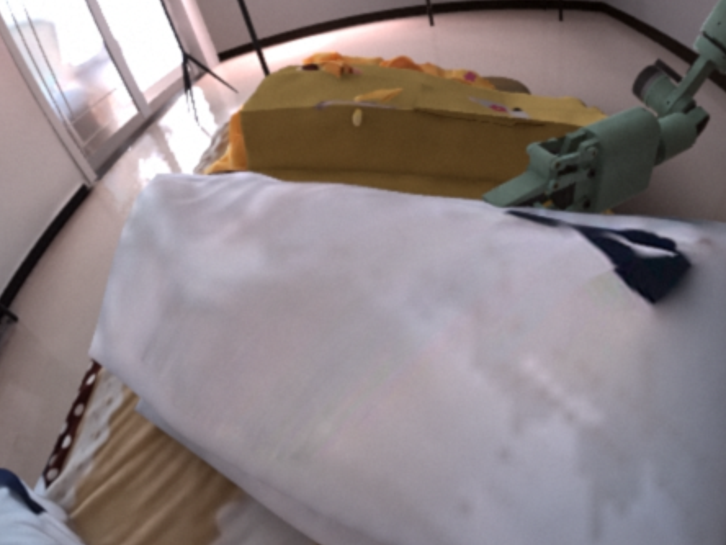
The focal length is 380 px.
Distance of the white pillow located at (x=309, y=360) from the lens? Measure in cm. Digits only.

22.7

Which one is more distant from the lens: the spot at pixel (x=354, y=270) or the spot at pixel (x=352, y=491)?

spot at pixel (x=354, y=270)

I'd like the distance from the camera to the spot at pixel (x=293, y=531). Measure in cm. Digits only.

36.6

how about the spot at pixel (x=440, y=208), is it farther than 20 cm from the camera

Yes.

